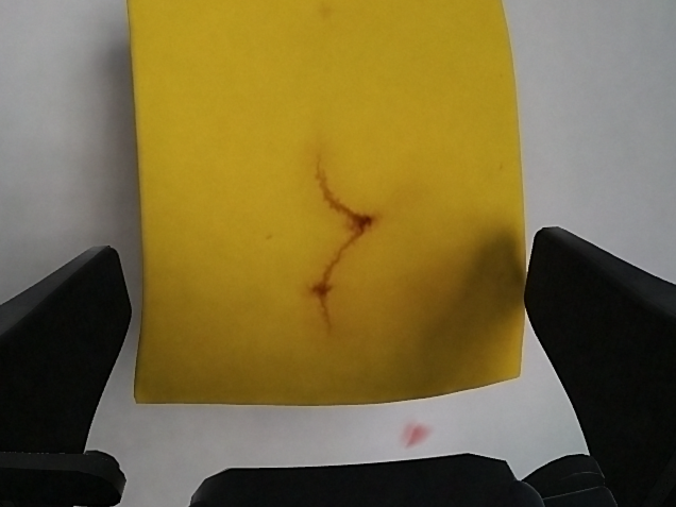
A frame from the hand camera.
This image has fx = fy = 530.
is the yellow sponge at pixel (349, 171) further away than 8 centimetres from cam Yes.
quick q: pixel (457, 60) farther from cam than pixel (273, 421)? No.
What's the distance from my viewpoint to pixel (81, 64)? A rough figure will do. Write numbers in words. Seventeen centimetres.
